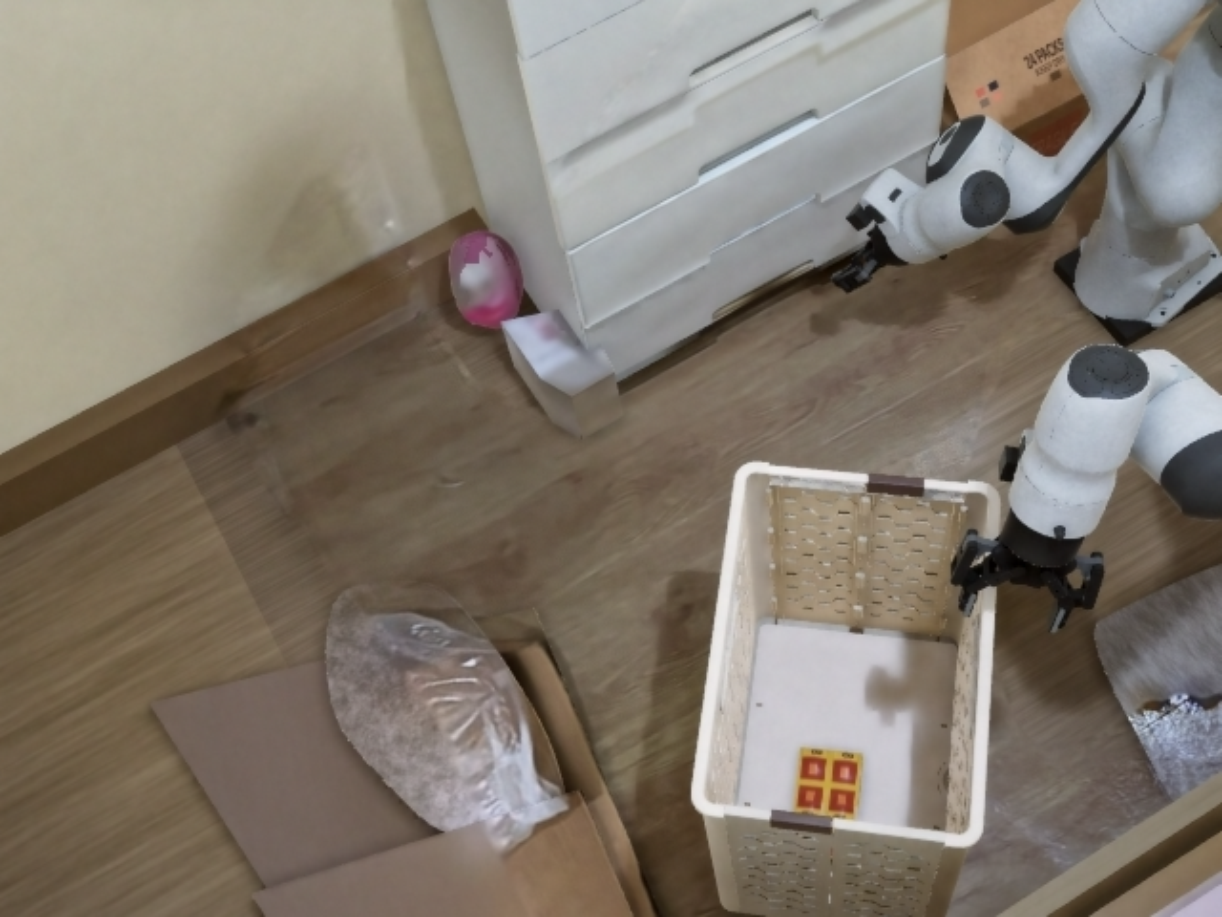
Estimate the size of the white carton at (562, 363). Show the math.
Physical size: about 19.9 cm
Opposite edges: (533, 315), (601, 428)
Size in pixels = sqrt((601 - 533)^2 + (428 - 315)^2) = 132 px
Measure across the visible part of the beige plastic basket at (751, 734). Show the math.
Physical size: about 29.1 cm
Opposite edges: (706, 684), (988, 709)
Size in pixels = sqrt((988 - 706)^2 + (709 - 684)^2) = 283 px
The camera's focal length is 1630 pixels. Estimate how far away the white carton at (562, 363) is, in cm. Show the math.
Distance = focal length * physical size / size in pixels = 1630 * 19.9 / 132 = 245.7 cm
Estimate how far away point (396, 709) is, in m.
2.245
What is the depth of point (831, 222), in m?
2.449
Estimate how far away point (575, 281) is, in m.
2.199
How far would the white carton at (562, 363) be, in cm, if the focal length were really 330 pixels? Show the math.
Distance = focal length * physical size / size in pixels = 330 * 19.9 / 132 = 49.7 cm
